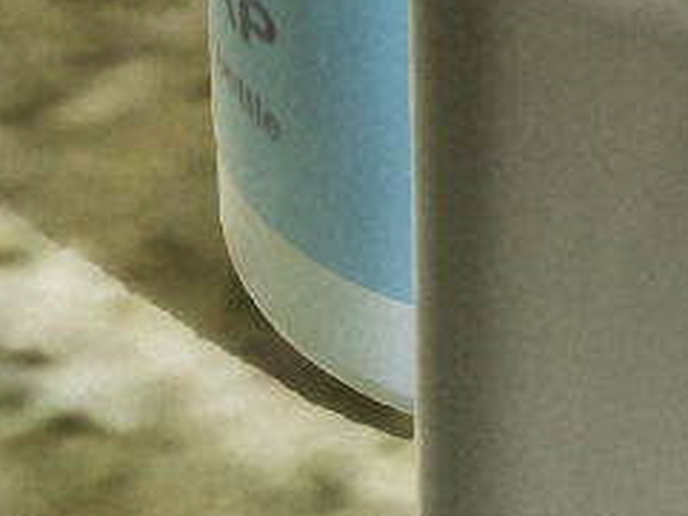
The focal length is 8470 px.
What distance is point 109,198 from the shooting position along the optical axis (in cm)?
72.2

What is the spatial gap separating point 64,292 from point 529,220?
6.72 inches

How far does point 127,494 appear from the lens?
687mm

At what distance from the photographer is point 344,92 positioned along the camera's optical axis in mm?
674

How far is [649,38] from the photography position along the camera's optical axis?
0.530 m

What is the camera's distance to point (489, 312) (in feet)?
1.805

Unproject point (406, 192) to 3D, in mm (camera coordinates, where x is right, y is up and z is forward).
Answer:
(5, 5, 675)

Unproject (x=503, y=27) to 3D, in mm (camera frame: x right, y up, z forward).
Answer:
(10, 15, 536)

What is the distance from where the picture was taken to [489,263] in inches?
21.57

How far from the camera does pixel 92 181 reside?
28.50 inches

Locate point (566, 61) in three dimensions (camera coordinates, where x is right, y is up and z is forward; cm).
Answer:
(1.4, 1.2, 53.4)

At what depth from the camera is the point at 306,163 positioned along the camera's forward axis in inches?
26.85

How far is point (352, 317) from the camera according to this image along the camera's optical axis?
0.687 m
